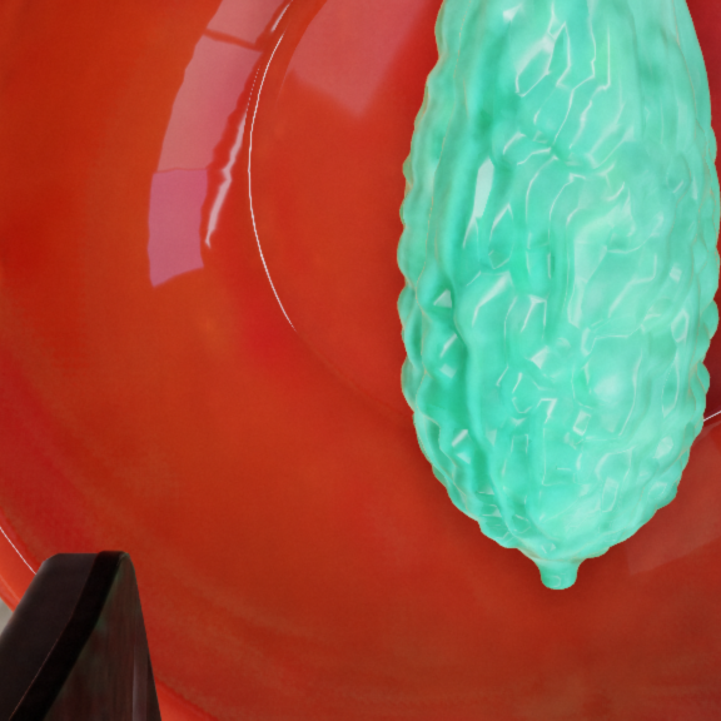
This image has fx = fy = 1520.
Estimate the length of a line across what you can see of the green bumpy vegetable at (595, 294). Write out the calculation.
Real span ≈ 4.1 cm
Edge pixels: (399, 294), (714, 294)
Span in the image = 714 − 399 = 315 px
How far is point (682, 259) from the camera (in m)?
0.186
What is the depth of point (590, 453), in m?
0.192
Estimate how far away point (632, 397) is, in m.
0.188
